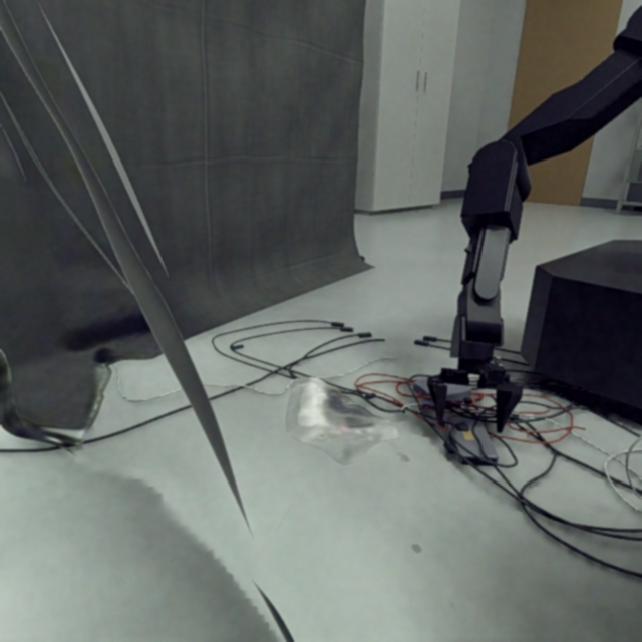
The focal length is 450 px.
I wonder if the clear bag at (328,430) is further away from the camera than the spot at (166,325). yep
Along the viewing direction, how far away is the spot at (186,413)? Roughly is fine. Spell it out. eighty-six centimetres
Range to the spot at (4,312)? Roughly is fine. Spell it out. eighty-seven centimetres
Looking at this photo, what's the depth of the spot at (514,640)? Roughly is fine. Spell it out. forty-seven centimetres
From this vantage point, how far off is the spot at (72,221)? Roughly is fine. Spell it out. one hundred centimetres
